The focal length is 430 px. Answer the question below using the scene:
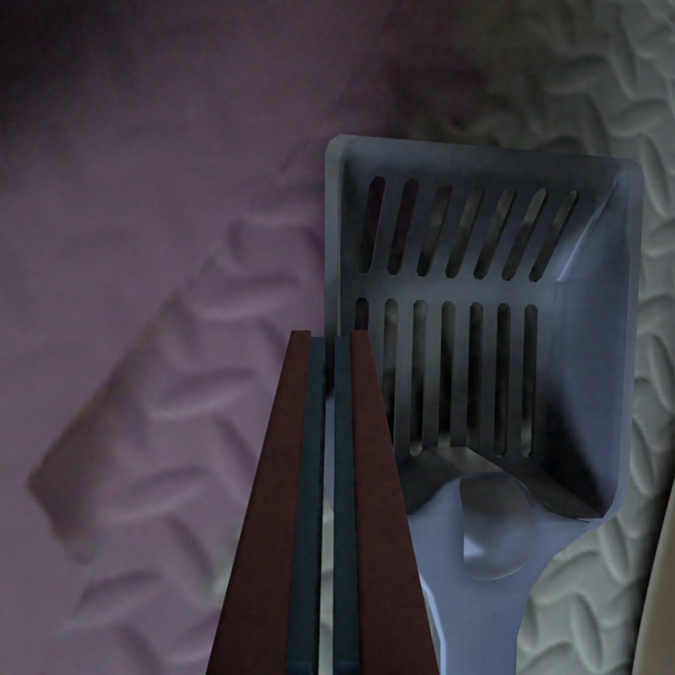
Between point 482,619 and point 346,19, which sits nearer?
point 482,619

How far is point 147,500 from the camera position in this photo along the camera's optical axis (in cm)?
12.0

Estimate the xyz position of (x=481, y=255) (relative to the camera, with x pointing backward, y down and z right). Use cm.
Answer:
(-14.6, -2.8, 4.9)

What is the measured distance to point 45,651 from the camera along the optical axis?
0.113 m

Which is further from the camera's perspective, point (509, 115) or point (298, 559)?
point (509, 115)

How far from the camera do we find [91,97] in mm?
117

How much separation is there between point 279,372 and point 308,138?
0.073 m

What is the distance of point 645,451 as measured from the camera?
162mm

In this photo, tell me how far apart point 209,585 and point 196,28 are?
0.161 metres

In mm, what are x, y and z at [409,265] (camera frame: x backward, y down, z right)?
(-130, -22, 22)

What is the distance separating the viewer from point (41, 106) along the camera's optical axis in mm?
114

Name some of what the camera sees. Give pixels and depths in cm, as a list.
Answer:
- grey litter scoop (508, 516): 9.9 cm

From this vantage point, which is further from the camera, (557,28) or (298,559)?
(557,28)

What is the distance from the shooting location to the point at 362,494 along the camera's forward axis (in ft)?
0.207

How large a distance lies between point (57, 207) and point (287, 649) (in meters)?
0.119

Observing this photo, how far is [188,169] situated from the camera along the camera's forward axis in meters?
0.123

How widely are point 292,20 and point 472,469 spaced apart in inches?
5.55

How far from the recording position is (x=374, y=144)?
106 millimetres
